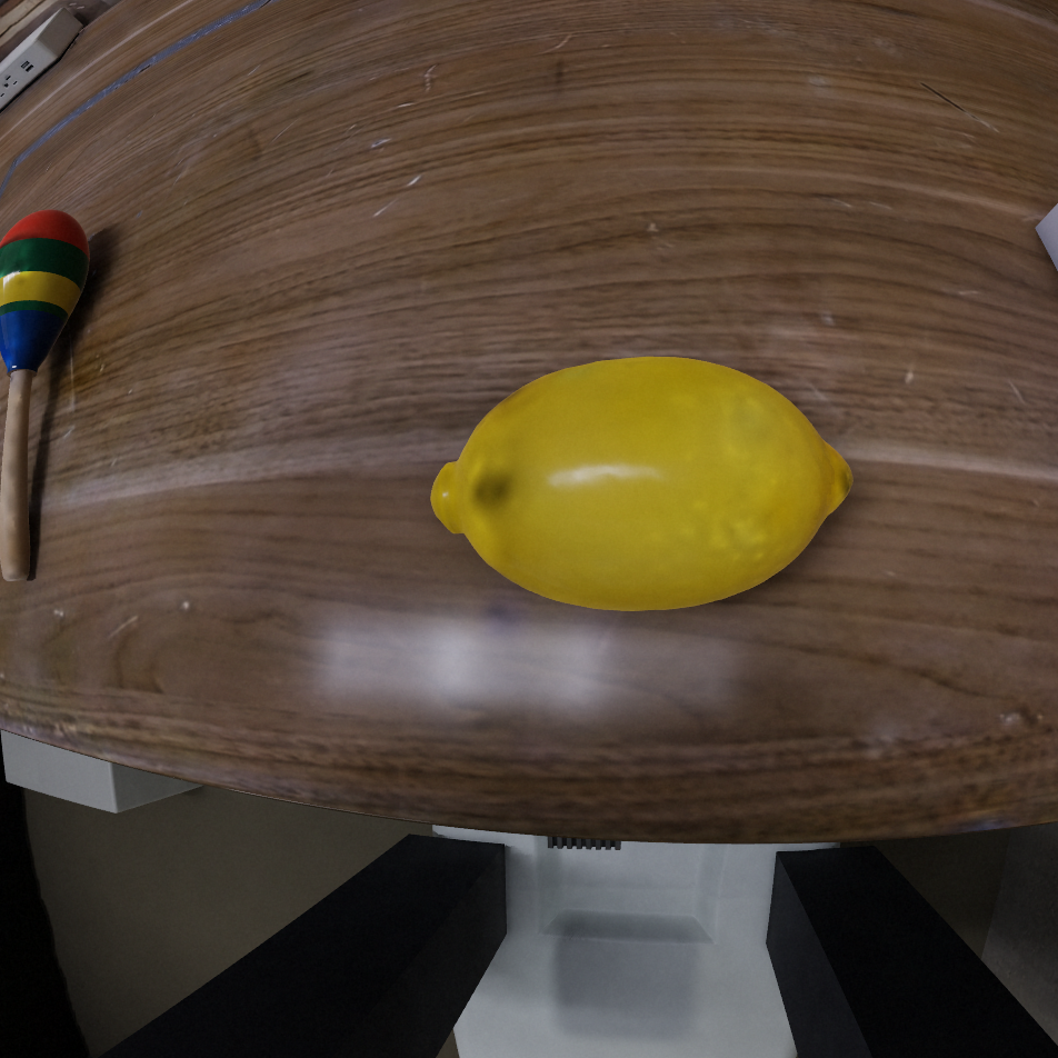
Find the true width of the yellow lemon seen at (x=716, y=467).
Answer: 6.4 centimetres
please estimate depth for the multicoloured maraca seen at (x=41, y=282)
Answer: 17.4 centimetres
